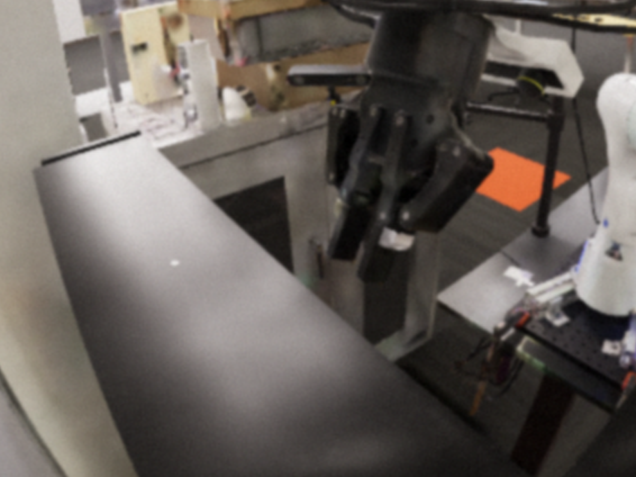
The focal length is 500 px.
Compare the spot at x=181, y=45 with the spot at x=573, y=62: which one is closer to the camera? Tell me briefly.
Looks like the spot at x=573, y=62.

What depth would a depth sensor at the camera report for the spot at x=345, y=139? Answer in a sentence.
I'd say 36.0 cm.

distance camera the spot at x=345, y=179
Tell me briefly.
Looks like 33.0 cm.

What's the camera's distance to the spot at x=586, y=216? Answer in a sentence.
It's 117.8 cm away.

